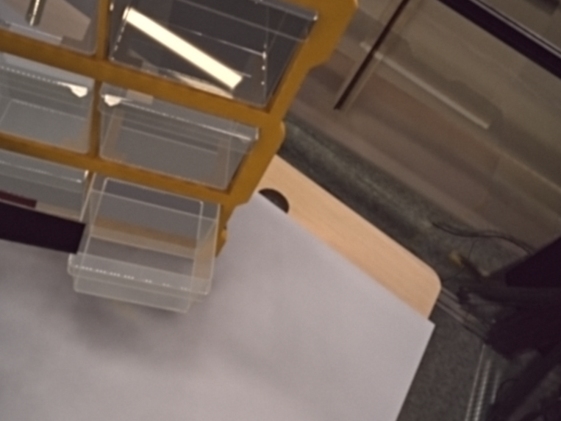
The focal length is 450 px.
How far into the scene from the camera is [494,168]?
198.1 centimetres

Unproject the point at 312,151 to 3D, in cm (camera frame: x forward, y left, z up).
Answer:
(160.2, -10.0, 19.7)

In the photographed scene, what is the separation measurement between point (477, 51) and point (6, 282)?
151.2 centimetres

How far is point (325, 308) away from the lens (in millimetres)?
517

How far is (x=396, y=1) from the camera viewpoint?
1.505 metres

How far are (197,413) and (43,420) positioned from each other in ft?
0.436

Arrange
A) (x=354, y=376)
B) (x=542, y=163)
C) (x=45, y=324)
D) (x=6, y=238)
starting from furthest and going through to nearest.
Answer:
(x=542, y=163) > (x=354, y=376) > (x=45, y=324) > (x=6, y=238)

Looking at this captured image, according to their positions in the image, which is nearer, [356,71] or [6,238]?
[6,238]

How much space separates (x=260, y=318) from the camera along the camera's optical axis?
0.475m

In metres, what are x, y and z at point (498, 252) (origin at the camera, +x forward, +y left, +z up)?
(1.669, -0.749, -0.157)

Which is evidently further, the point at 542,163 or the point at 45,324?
the point at 542,163

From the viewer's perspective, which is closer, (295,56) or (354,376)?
(295,56)

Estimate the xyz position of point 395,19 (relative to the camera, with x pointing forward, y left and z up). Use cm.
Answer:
(154.1, -34.9, 59.2)

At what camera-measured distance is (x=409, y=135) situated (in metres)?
1.887

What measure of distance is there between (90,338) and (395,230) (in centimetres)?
126.8

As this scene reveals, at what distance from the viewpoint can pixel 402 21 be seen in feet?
5.031

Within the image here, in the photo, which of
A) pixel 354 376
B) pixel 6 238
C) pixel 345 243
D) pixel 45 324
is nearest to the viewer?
pixel 6 238

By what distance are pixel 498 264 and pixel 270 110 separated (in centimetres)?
151.9

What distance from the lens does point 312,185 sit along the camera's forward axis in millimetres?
663

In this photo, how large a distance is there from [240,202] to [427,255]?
1233 millimetres

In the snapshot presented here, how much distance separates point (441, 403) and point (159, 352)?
1.027 m

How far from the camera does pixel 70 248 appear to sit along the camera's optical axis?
0.911 ft

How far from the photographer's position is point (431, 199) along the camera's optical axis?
5.572ft
